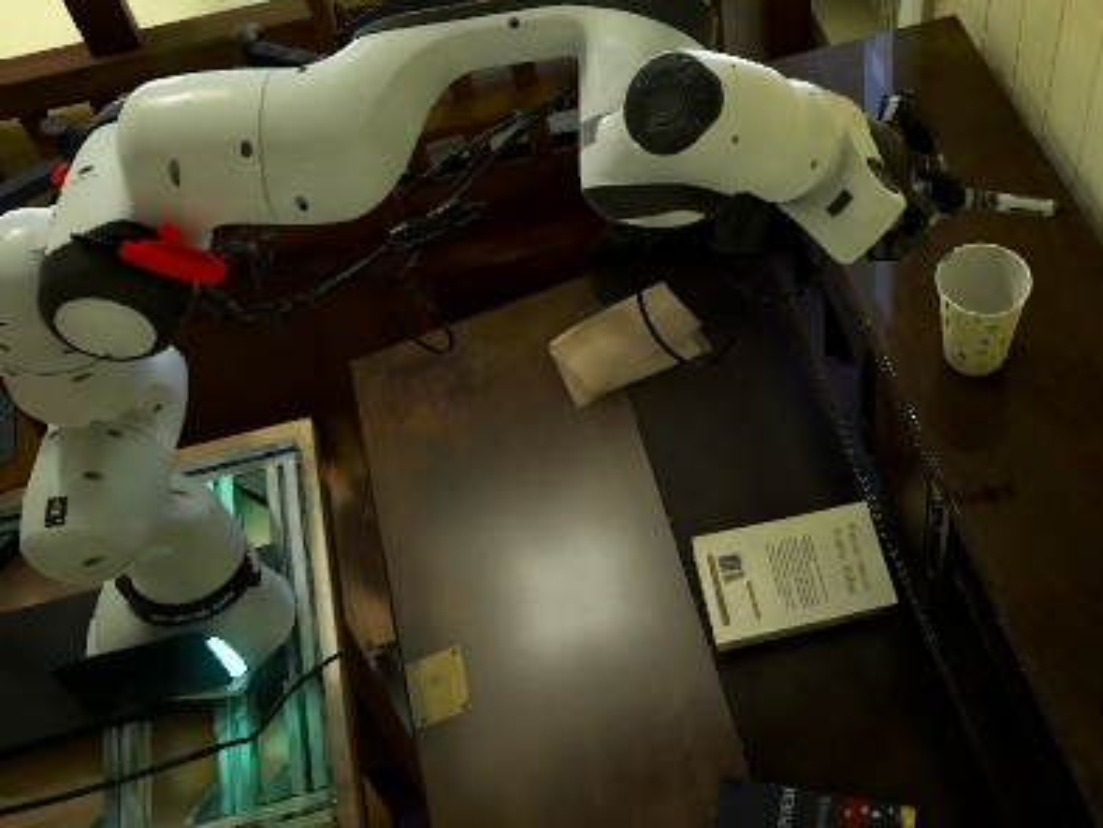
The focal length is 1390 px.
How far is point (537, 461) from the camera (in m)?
1.669
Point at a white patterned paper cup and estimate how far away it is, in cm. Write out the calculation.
Location: (992, 304)
Edge pixels: (983, 244), (983, 376)
Span in pixels = 376 - 244 = 132 px
Actual span ~ 12.9 cm
Distance from the camera = focal length * actual span / span in pixels = 1390 * 12.9 / 132 = 135.8 cm
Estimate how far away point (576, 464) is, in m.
1.655
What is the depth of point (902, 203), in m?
0.971
